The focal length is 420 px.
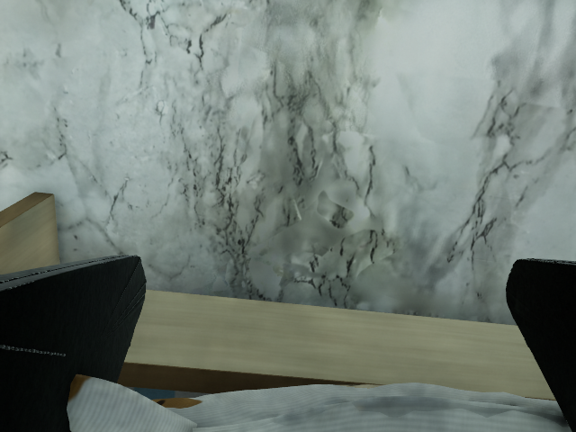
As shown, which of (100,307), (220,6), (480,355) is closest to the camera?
(100,307)

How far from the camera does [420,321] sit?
0.21 m

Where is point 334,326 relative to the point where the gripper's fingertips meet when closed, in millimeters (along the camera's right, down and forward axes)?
(12, 42, 99)

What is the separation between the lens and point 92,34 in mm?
229

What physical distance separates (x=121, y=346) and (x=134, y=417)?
0.02 m

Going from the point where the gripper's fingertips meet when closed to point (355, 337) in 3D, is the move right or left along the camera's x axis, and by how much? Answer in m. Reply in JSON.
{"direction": "right", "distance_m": 0.021}

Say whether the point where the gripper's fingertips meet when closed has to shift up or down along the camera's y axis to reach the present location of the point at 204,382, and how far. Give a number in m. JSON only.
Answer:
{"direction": "down", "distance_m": 0.054}

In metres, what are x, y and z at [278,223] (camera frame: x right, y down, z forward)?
(-0.006, 0.005, 0.271)

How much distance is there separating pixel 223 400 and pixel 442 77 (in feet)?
0.70

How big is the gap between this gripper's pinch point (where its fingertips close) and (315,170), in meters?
0.17

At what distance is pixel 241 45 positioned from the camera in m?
0.23

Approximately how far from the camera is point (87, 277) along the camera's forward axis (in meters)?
0.07

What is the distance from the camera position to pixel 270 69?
0.777 ft

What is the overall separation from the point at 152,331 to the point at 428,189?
181 millimetres

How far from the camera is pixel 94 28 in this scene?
22.8 centimetres

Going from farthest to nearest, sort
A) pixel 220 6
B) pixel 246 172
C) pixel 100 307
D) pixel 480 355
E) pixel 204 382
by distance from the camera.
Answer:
pixel 246 172, pixel 220 6, pixel 480 355, pixel 204 382, pixel 100 307

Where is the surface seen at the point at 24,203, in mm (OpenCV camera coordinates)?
(-150, -7, 240)

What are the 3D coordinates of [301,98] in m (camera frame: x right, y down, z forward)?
(0.008, -0.068, 0.243)

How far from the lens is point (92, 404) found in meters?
0.07

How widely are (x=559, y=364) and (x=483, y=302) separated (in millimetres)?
227

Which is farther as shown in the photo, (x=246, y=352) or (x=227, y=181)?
(x=227, y=181)

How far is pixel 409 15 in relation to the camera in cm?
22.8

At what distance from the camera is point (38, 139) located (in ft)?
0.82

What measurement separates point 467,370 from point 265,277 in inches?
5.62

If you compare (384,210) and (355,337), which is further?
(384,210)

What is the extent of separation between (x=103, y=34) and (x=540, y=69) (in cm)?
24.4
